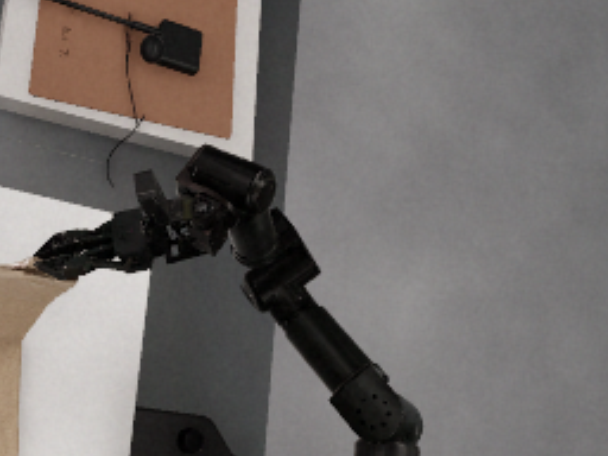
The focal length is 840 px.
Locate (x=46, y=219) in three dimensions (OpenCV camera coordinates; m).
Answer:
(-0.521, -0.017, 1.655)

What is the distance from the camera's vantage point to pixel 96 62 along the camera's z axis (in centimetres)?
256.6

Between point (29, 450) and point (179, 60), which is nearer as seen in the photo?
point (29, 450)

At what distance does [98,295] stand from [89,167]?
993 mm

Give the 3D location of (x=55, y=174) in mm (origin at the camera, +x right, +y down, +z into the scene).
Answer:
(-760, -165, 2512)

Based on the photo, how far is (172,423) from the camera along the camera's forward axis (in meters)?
2.187

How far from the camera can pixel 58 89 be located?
2475 millimetres

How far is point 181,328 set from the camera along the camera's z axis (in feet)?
8.549

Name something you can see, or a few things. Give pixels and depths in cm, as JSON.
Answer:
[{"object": "white box", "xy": [186, 146], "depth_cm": 268.9}]

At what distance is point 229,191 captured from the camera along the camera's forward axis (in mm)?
1238

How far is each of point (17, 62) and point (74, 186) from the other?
40.7 cm

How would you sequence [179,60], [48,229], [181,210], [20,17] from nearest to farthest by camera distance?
[181,210] → [48,229] → [20,17] → [179,60]

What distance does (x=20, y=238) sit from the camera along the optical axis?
5.301 ft

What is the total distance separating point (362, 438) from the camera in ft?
4.226

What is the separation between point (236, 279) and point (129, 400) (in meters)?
1.121

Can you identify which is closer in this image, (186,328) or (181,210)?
(181,210)

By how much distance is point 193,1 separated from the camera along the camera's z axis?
110.98 inches

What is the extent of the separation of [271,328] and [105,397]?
3.881 ft
